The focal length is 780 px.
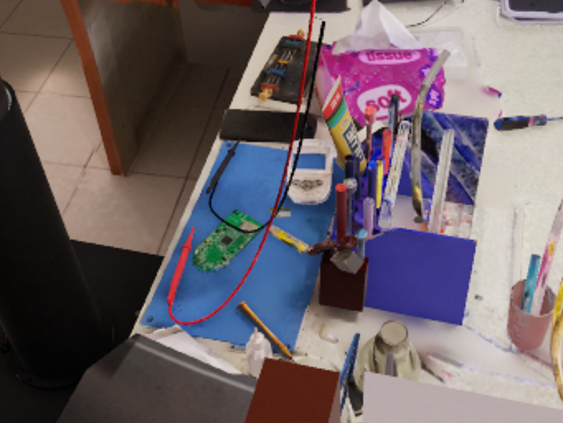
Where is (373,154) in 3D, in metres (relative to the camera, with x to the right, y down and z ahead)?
(0.128, -0.079, 1.065)

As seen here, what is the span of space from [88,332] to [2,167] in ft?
1.48

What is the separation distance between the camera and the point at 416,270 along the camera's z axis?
92.4cm

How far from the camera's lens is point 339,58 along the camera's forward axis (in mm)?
1210

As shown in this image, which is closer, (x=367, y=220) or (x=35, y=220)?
(x=367, y=220)

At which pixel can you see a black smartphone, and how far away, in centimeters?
(245, 123), 124.6 centimeters

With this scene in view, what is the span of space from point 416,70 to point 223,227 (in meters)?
0.39

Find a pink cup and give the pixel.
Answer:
(529, 331)

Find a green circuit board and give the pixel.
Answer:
(225, 235)

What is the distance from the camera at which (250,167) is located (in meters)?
1.19

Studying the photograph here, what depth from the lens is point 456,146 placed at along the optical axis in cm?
103.9

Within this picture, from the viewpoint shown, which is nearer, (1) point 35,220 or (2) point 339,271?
(2) point 339,271

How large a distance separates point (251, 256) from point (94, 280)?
649mm

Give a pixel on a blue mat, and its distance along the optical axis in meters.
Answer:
[293, 285], 1.038 meters

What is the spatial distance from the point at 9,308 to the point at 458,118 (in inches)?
30.89

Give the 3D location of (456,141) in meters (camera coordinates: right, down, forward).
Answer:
(0.235, -0.094, 1.032)

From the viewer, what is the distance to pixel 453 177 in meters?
1.08

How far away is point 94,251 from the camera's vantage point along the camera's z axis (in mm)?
1668

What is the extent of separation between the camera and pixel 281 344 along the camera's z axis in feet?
3.18

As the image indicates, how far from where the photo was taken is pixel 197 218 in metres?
1.12

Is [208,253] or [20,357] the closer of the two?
[208,253]
